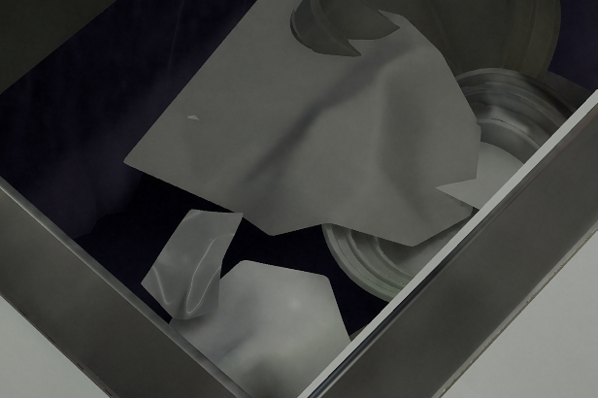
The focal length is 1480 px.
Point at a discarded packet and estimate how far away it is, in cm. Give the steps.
Position in the image: (187, 261)
Endpoints: (173, 317), (202, 210)
Apparent size = √((202 − 173)² + (317 − 210)²) = 111 px
Actual size ≈ 4.0 cm
Depth = focal length × actual size / apparent size = 1480 × 4.0 / 111 = 53.3 cm
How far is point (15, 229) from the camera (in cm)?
30.9
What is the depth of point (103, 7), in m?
0.440
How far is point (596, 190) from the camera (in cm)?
30.6
